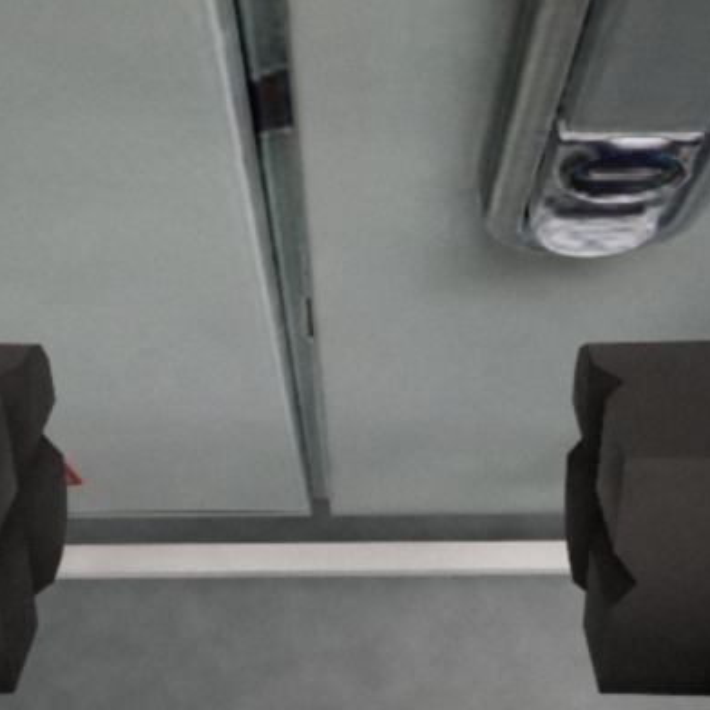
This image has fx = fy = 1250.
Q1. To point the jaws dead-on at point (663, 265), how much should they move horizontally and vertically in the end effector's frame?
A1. 5.2 centimetres right, 3.6 centimetres down

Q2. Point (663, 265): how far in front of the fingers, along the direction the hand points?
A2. 10.8 centimetres

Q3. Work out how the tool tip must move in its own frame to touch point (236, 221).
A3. 1.6 centimetres left, 2.3 centimetres down, 9.4 centimetres forward

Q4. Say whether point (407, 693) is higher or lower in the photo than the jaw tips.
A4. lower

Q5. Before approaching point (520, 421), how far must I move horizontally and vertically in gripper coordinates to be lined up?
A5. 4.0 centimetres right, 11.0 centimetres down

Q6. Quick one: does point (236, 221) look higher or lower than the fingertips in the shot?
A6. higher

